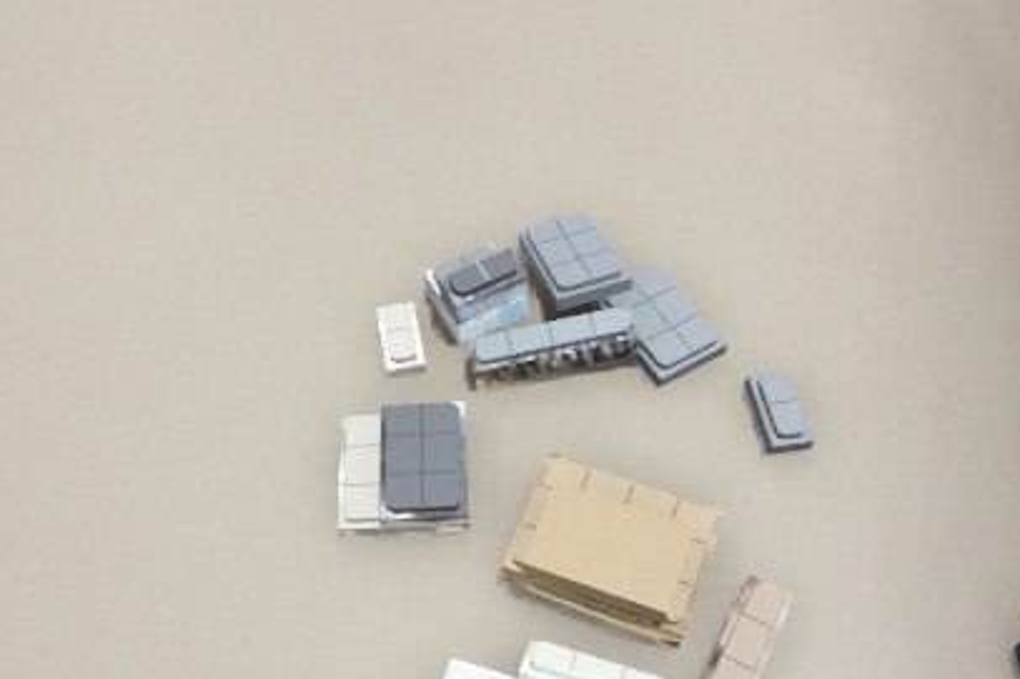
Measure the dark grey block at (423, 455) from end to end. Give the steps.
True size ≈ 2.3 cm
Edges: (423, 404), (423, 525)
Apparent size = 525 - 404 = 121 px
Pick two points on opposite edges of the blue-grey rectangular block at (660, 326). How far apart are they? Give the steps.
True size ≈ 2.0 cm
Edges: (631, 291), (694, 368)
Apparent size = √((694 - 631)² + (368 - 291)²) = 99 px
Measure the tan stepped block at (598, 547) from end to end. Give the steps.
True size ≈ 2.4 cm
Edges: (536, 527), (679, 575)
Apparent size = √((679 - 536)² + (575 - 527)²) = 151 px
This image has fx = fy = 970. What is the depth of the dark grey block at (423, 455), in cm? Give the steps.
Distance from the camera = focal length · true size / apparent size = 970 · 2.3 / 121 = 18.4 cm
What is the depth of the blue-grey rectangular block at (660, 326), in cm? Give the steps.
Distance from the camera = focal length · true size / apparent size = 970 · 2.0 / 99 = 19.6 cm
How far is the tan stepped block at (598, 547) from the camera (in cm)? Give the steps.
Distance from the camera = focal length · true size / apparent size = 970 · 2.4 / 151 = 15.4 cm
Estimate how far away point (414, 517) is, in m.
0.17
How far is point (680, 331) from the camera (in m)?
0.19
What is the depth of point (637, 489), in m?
0.17
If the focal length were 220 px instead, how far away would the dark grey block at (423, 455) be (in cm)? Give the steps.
Distance from the camera = focal length · true size / apparent size = 220 · 2.3 / 121 = 4.2 cm
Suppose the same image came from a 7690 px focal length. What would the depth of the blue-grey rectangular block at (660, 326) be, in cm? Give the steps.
Distance from the camera = focal length · true size / apparent size = 7690 · 2.0 / 99 = 155.4 cm
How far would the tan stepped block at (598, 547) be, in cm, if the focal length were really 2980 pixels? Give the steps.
Distance from the camera = focal length · true size / apparent size = 2980 · 2.4 / 151 = 47.4 cm
